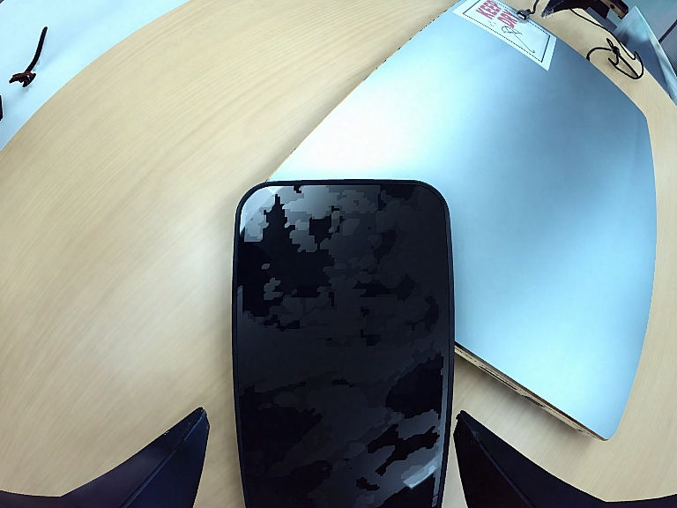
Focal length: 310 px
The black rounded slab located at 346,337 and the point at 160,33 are 11 inches apart.
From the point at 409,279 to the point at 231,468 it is 4 inches.
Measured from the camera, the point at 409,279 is 4 inches away.
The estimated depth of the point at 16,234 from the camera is 5 inches.
